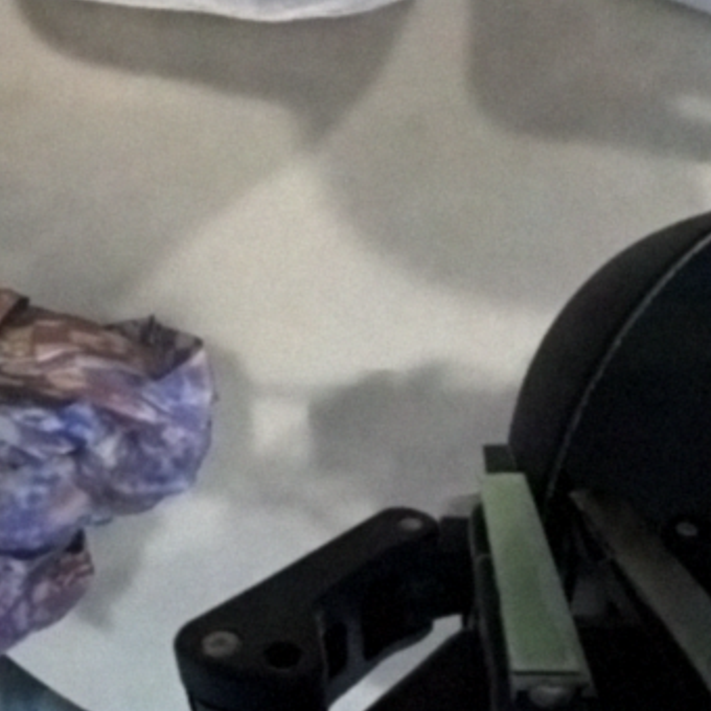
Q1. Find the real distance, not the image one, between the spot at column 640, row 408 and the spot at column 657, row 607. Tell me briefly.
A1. My estimate is 137 mm.

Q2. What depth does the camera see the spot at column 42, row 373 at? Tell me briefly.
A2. Approximately 199 mm.

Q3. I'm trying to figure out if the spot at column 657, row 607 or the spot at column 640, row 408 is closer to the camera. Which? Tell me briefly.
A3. The spot at column 657, row 607 is closer to the camera.

